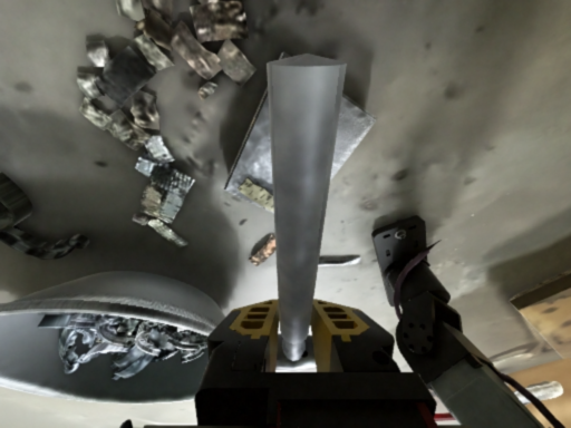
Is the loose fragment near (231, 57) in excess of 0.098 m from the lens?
yes
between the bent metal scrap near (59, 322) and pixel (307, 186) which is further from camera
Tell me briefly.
Looks like the bent metal scrap near (59, 322).
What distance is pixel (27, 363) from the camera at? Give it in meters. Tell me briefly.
Close to 0.320 m.
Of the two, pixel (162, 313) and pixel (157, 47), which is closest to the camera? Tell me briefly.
Pixel (157, 47) is the nearer one.
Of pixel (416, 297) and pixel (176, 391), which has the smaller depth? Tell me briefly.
Pixel (416, 297), it seems.
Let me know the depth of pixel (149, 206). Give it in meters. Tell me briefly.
Close to 0.254 m.
